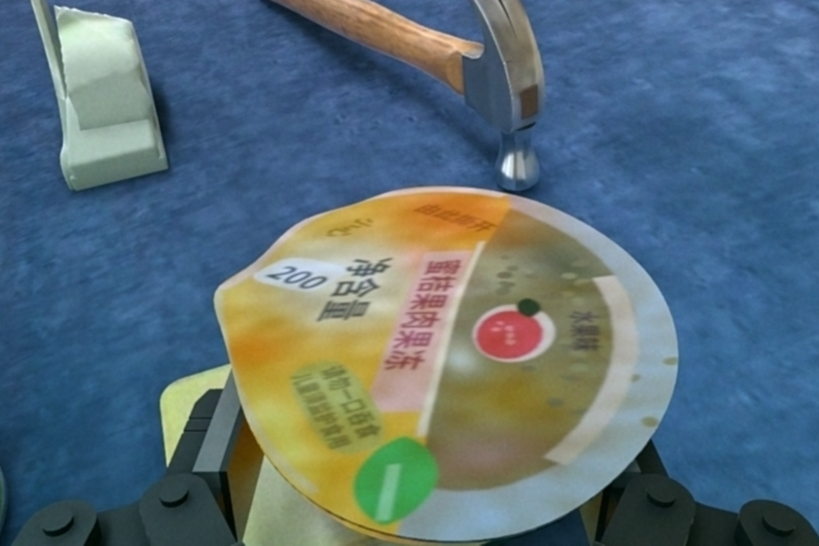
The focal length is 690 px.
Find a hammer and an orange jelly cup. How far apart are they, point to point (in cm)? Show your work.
Hammer: pixel (505, 57), depth ≈ 28.6 cm
Orange jelly cup: pixel (486, 430), depth ≈ 13.3 cm
Gap across the image ≈ 12.0 cm
Depth gap = 28.6 - 13.3 = 15.3 cm
Total distance = √(gap across the image² + depth gap²) = √(12.0² + 15.3²) = 19.4 cm
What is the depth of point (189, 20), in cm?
48.1
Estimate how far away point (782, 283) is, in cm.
27.7
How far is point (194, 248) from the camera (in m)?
0.307
